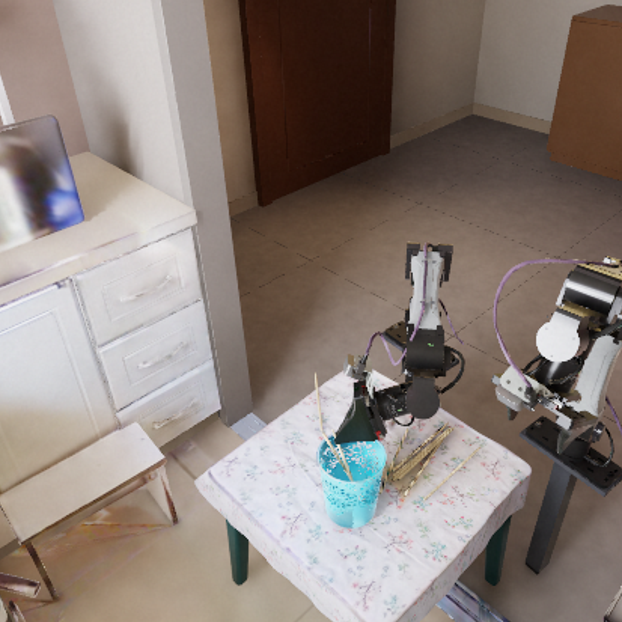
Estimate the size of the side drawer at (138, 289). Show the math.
Physical span: about 31.1 cm
Edge pixels: (84, 312), (197, 265)
Span in pixels = sqrt((197 - 84)^2 + (312 - 265)^2) = 122 px
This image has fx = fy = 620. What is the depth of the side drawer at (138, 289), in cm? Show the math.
Distance = focal length * physical span / span in pixels = 620 * 31.1 / 122 = 158.0 cm
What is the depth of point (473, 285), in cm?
263.9
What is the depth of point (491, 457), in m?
1.341
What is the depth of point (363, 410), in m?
1.112
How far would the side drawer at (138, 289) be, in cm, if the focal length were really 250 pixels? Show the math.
Distance = focal length * physical span / span in pixels = 250 * 31.1 / 122 = 63.7 cm
